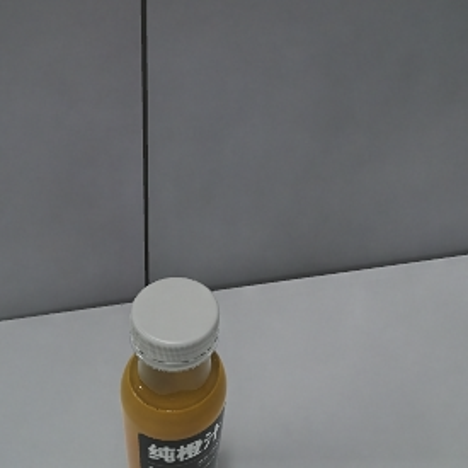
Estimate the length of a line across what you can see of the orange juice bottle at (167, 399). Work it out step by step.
True size ≈ 5.0 cm
Edge pixels: (120, 399), (225, 399)
Size in pixels = 225 - 120 = 105 px
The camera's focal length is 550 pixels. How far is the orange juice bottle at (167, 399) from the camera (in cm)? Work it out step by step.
Depth = focal length · true size / size in pixels = 550 · 5.0 / 105 = 26.2 cm
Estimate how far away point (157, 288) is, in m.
0.24
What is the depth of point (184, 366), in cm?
23.6
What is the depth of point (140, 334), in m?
0.23
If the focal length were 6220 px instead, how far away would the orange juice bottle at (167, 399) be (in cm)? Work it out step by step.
Depth = focal length · true size / size in pixels = 6220 · 5.0 / 105 = 296.2 cm
